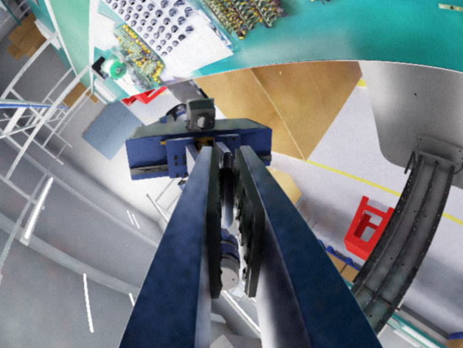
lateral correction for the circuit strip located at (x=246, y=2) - right
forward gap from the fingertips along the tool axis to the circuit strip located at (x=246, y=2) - 0.23 m
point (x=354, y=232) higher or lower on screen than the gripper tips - lower
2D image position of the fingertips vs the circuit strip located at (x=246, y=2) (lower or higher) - lower
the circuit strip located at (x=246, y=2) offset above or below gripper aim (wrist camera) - 0.17 m up
